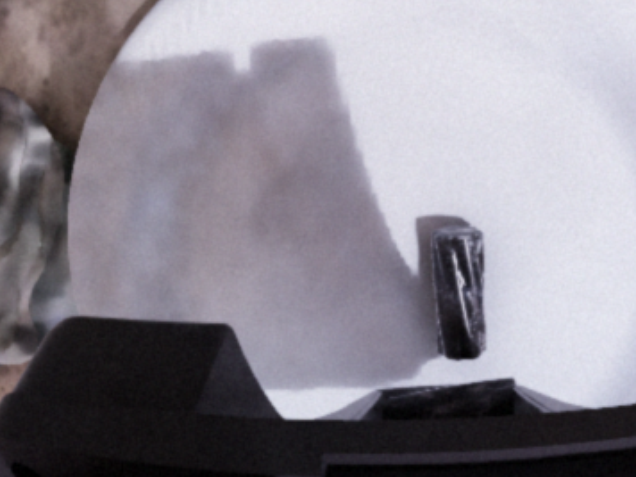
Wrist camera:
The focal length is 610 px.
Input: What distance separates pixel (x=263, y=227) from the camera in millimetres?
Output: Around 190 mm.
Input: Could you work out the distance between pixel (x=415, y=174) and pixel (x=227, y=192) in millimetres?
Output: 59 mm or so.
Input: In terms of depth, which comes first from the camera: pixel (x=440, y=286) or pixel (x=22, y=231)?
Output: Pixel (x=440, y=286).
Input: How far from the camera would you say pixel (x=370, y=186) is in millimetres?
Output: Roughly 181 mm.
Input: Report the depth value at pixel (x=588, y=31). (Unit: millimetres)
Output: I'd say 148 mm.
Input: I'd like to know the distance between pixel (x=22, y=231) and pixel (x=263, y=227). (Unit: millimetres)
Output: About 90 mm apart.
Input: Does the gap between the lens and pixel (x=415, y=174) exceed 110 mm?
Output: yes
